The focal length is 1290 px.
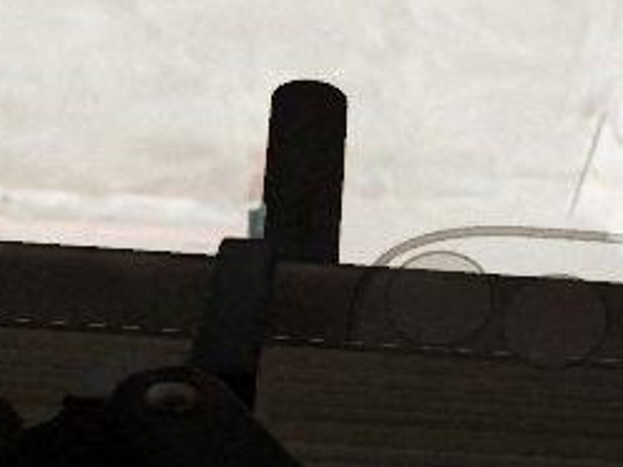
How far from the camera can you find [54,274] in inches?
7.06

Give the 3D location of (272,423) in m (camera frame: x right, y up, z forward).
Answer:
(-0.005, -0.025, 0.172)

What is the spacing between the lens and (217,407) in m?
0.116

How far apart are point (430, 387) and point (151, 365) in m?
0.054

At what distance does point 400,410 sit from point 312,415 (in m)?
0.012

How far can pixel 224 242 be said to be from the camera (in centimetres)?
15.6

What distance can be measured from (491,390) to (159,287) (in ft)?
0.157

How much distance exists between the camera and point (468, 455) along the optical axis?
0.559 ft

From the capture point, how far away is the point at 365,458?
6.79 inches

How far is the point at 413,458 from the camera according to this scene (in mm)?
172

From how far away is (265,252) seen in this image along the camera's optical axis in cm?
15.4

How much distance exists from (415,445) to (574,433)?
22mm

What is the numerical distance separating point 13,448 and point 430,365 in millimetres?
78

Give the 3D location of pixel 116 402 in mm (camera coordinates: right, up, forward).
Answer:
(-18, -15, 116)

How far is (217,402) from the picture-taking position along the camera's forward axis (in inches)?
4.58

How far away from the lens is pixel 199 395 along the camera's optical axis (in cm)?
11.8

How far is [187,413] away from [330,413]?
0.201ft

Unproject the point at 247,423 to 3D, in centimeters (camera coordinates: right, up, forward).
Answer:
(-0.6, -1.7, 11.3)
